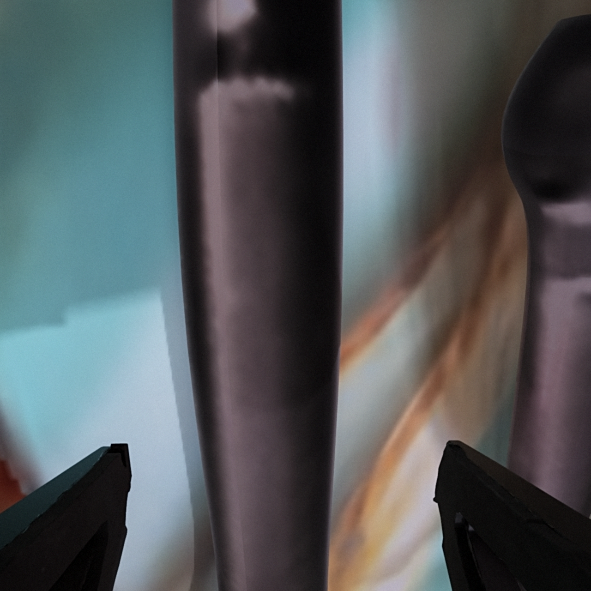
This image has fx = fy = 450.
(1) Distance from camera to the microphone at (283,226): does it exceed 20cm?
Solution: no
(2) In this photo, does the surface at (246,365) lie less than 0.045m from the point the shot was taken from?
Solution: no
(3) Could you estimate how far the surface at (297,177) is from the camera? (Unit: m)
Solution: 0.095m
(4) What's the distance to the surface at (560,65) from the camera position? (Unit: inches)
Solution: 4.6in
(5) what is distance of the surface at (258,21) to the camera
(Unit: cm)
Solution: 8.6cm
